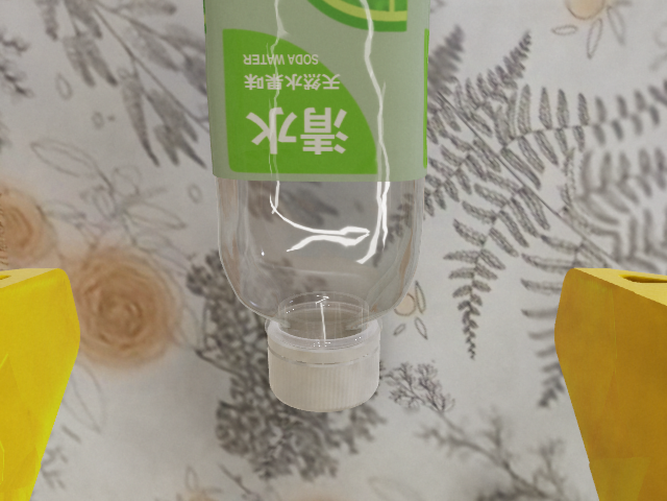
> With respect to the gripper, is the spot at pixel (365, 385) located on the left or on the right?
Right
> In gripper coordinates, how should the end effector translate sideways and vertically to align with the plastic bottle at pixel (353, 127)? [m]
0.007 meters to the right, then 0.013 meters up
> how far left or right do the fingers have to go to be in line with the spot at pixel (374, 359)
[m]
0.014 meters to the right
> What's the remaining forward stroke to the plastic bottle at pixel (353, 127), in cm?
About 4.6 centimeters
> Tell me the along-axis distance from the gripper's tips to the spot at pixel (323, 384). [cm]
About 4.2 centimeters
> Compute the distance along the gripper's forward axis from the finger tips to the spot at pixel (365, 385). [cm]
About 4.6 centimeters
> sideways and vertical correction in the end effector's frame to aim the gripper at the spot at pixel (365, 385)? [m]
0.011 meters to the right, then 0.057 meters down
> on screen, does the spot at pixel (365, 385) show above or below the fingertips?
Below
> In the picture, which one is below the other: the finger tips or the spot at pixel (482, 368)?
The spot at pixel (482, 368)
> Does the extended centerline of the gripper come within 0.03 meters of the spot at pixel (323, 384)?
No
